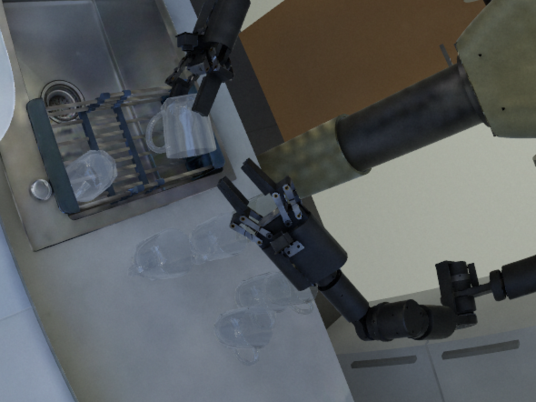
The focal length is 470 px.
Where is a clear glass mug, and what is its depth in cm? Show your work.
Position in the image: (197, 134)
Opposite edges: (145, 134), (210, 121)
Apparent size = sqrt((210 - 145)**2 + (134 - 121)**2) = 66 px
True size ~ 9.6 cm
Distance from the camera = focal length * true size / apparent size = 470 * 9.6 / 66 = 68.4 cm
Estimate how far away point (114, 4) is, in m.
1.056
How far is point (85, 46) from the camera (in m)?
1.055
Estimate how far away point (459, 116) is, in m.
0.856
